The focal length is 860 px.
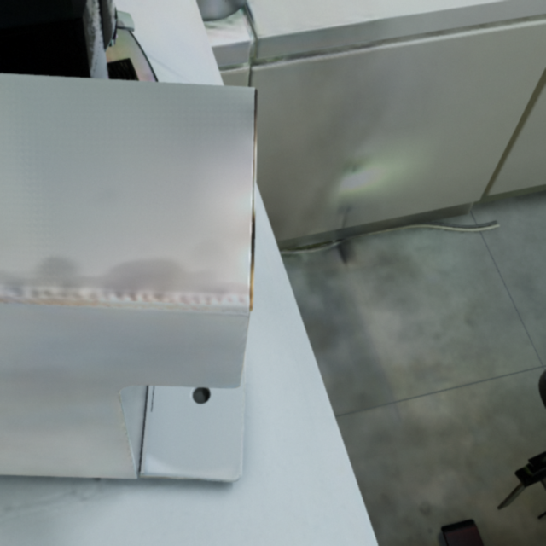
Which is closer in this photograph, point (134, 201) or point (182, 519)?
point (134, 201)

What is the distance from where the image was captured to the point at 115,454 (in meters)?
0.765

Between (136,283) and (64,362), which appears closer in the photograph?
(136,283)

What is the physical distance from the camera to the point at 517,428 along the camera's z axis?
1.821m

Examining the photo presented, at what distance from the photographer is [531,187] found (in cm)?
209.6

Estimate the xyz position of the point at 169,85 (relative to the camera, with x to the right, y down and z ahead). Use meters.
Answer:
(-0.072, -0.130, 0.598)

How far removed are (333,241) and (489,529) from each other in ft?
2.348

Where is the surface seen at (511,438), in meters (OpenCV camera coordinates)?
(0.501, 0.349, 1.809)

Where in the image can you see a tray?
(145, 415)

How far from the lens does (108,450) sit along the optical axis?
0.755 metres

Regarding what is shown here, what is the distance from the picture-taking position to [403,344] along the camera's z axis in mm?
1899

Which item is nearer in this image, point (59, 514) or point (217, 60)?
point (59, 514)

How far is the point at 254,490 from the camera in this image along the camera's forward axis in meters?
0.851

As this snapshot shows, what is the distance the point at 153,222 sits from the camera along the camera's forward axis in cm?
54.3

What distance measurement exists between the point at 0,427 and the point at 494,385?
1362 mm

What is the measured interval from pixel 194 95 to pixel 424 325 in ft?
4.621

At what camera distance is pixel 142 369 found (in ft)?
1.971

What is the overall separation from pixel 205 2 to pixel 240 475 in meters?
0.764
